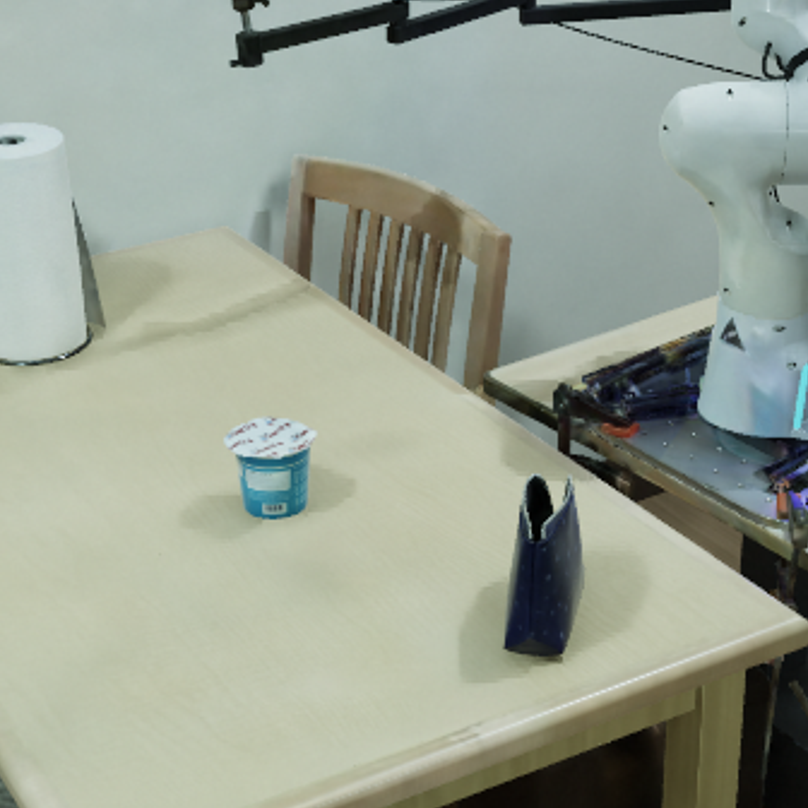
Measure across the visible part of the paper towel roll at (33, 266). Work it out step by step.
Real size ~ 30.5 cm
Endpoints: (13, 122), (47, 357)
Size in pixels = sqrt((47 - 13)**2 + (357 - 122)**2) = 237 px
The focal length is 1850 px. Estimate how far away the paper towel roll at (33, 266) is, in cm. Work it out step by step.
Distance from the camera = focal length * real size / size in pixels = 1850 * 30.5 / 237 = 238.1 cm
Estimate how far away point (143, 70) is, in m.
2.71
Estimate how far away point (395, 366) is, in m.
2.36
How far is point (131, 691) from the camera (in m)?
1.74
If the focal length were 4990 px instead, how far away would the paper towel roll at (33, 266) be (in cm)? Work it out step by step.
Distance from the camera = focal length * real size / size in pixels = 4990 * 30.5 / 237 = 642.2 cm
